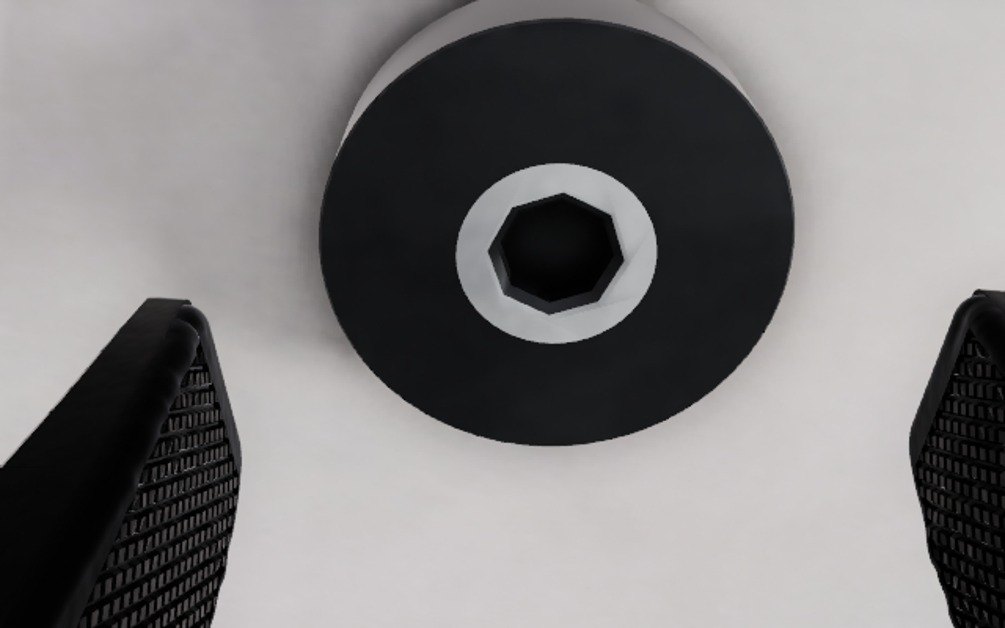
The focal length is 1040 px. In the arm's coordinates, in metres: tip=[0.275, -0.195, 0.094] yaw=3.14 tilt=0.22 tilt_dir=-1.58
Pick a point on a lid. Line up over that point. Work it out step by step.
Lid: pixel (551, 178)
Spot straight below the gripper: (566, 239)
Offset right in the picture ~ -0.002 m
Offset up in the picture ~ 0.010 m
Picture right, in the arm's axes = (cos(yaw), sin(yaw)) = (cos(3.14), sin(3.14)) = (-1.000, 0.002)
Picture up, in the arm's axes = (-sin(yaw), cos(yaw)) = (-0.002, -1.000)
Move = offset right * picture right + offset up * picture up = -0.002 * (-1.000, 0.002) + 0.010 * (-0.002, -1.000) = (0.002, -0.010) m
Goal = tip + move = (0.275, -0.195) + (0.002, -0.010) = (0.277, -0.205) m
Length of the move = sqrt(0.002**2 + (-0.010)**2) = 0.010 m
Lined up before the move (within 0.02 m)? 0.010 < 0.02, so yes
